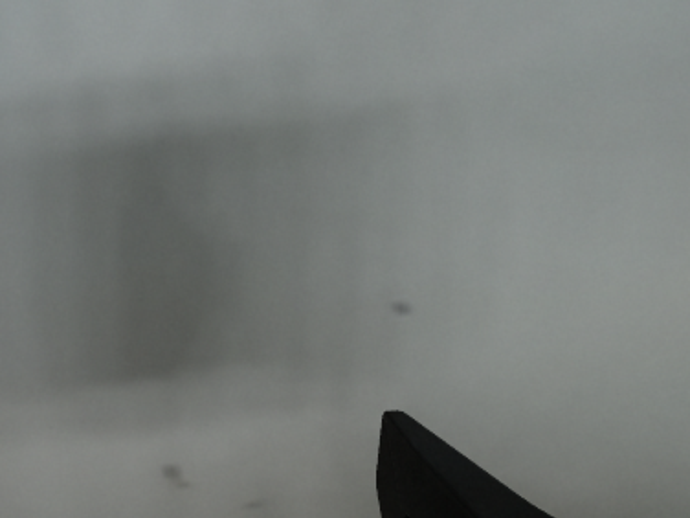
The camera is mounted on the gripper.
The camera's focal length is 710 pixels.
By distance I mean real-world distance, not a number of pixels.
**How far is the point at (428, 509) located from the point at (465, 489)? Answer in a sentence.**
The point at (428, 509) and the point at (465, 489) sit about 0.9 cm from each other.

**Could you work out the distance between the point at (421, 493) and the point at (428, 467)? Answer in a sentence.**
From the point at (421, 493) to the point at (428, 467) it is 0.5 cm.

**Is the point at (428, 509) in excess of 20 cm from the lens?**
no

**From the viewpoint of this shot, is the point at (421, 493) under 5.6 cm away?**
no

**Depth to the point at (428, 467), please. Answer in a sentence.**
The z-distance from the camera to the point at (428, 467) is 8.9 cm.

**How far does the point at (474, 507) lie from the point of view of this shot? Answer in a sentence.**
Looking through the camera, the point at (474, 507) is about 7.8 cm away.

